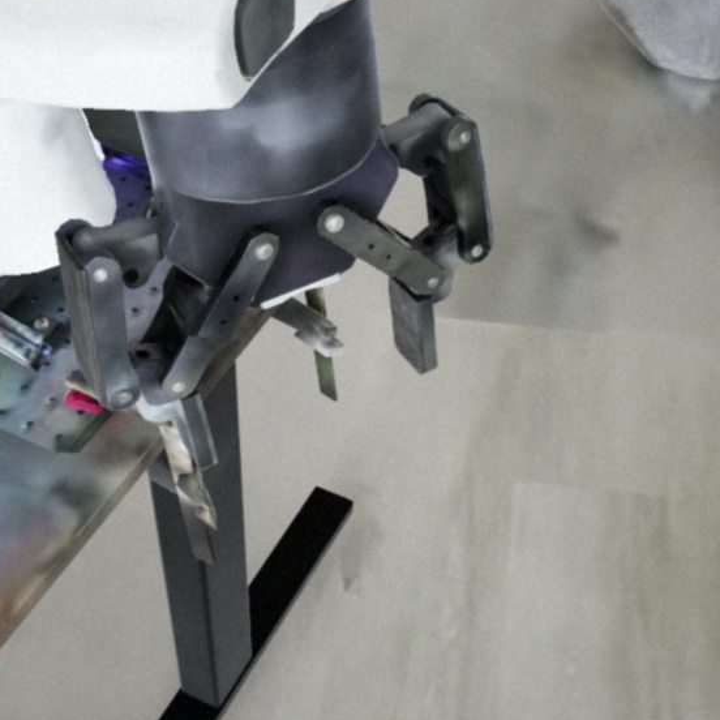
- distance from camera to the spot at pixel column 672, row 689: 1.46 m.
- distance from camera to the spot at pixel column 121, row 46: 0.24 m.
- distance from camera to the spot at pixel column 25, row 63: 0.25 m.
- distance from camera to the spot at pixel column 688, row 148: 2.26 m.
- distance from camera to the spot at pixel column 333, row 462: 1.71 m.
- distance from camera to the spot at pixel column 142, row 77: 0.25 m.
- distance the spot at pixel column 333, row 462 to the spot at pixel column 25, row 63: 1.47 m.
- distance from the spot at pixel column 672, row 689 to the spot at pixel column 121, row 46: 1.39 m.
